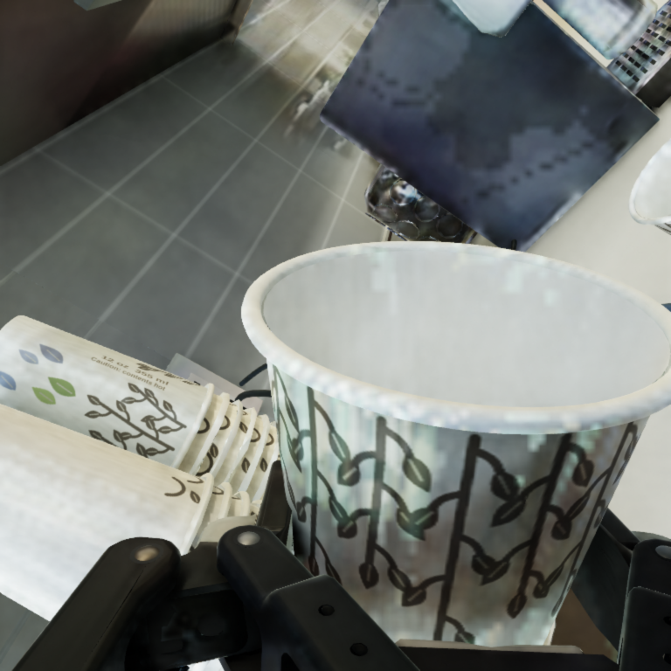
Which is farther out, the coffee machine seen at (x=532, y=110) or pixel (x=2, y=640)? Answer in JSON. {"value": "coffee machine seen at (x=532, y=110)"}
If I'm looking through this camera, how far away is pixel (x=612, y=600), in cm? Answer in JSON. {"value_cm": 12.1}
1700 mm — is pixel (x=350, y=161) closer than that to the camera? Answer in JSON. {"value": true}
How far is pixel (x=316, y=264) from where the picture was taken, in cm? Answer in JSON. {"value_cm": 14.5}
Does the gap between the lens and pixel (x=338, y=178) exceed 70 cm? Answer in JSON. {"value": true}
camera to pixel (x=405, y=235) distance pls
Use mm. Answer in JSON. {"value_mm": 1039}
